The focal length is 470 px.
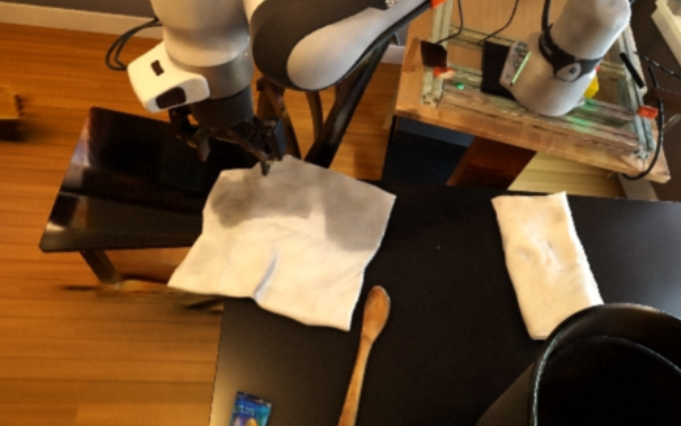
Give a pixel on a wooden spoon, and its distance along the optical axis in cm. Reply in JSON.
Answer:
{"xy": [381, 311], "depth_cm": 73.1}

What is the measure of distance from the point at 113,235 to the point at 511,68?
966mm

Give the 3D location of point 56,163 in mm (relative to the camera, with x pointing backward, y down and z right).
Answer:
(-1631, -173, -998)

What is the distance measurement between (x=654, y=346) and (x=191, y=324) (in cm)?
121.6

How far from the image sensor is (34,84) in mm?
1789

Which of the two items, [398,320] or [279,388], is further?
[398,320]

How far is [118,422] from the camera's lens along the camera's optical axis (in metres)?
1.27

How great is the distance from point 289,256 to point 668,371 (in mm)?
507

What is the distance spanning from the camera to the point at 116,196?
1107mm

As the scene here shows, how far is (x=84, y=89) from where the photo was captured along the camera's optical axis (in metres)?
1.81

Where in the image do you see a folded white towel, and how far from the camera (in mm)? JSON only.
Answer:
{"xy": [557, 268], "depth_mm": 762}

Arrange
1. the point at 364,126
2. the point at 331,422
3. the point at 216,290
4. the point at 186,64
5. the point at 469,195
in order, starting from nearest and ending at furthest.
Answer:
the point at 186,64, the point at 331,422, the point at 216,290, the point at 469,195, the point at 364,126

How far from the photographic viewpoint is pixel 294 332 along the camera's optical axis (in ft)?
2.31

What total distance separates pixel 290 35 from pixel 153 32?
1891 millimetres

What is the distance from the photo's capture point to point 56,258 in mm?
1467

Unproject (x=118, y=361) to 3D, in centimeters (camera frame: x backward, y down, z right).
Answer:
(-134.8, 41.9, -63.1)

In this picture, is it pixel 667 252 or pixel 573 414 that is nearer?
pixel 573 414

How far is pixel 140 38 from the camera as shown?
1997 millimetres

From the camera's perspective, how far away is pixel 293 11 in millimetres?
360
